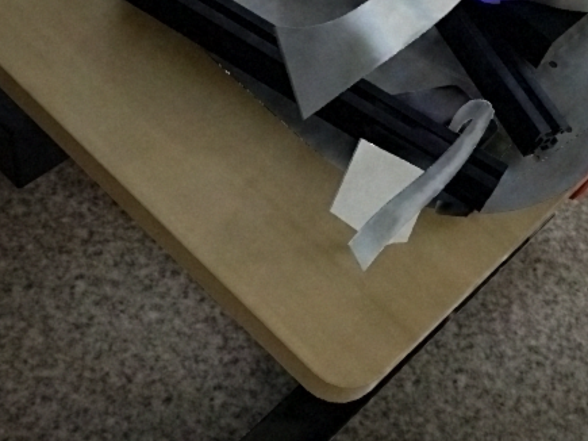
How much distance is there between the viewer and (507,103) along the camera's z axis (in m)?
0.594

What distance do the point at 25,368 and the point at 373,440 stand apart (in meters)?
0.467

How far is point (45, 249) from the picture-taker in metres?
1.281

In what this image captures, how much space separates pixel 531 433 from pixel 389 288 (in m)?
0.835

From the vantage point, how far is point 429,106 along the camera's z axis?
1.883ft

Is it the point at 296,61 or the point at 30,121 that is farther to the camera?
the point at 30,121

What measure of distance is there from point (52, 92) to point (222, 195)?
120 millimetres

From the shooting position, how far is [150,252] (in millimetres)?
1308

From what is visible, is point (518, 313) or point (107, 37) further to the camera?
point (518, 313)

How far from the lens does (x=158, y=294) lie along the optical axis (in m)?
1.276

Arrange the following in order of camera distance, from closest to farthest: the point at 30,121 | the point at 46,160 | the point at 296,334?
1. the point at 296,334
2. the point at 30,121
3. the point at 46,160

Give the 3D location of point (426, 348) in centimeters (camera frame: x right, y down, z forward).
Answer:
(19.2, 18.5, 130.5)

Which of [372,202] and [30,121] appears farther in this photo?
[30,121]

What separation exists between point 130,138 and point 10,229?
80.1 centimetres

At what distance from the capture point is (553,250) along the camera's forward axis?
1.435 meters

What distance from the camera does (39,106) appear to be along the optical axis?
0.549 metres

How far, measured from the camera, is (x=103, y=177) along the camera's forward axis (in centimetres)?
54.2

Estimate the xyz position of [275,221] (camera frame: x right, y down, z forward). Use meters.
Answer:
(-0.011, 0.000, 0.534)

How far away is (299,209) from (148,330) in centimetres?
74.8

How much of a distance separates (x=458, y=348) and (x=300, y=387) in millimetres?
271

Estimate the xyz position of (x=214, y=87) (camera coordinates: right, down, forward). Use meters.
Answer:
(-0.050, -0.083, 0.578)

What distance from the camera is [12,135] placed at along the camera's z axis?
1.127 meters

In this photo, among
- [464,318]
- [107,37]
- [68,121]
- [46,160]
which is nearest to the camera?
[68,121]
